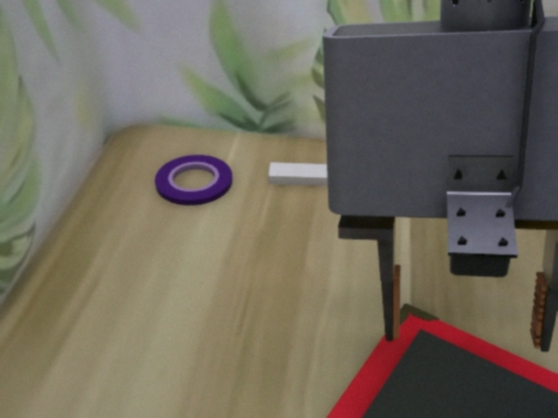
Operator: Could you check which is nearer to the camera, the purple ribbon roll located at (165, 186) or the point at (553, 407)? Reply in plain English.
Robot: It's the point at (553, 407).
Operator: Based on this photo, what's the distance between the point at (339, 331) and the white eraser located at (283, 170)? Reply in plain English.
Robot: About 18.5 cm apart.
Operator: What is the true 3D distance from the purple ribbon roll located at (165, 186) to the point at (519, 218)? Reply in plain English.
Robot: 35.2 cm
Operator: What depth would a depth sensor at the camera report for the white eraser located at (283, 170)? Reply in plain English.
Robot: Roughly 57.5 cm.
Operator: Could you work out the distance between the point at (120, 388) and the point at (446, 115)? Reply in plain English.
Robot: Around 27.0 cm.
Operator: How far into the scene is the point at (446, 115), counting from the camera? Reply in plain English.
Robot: It's about 27.0 cm away.
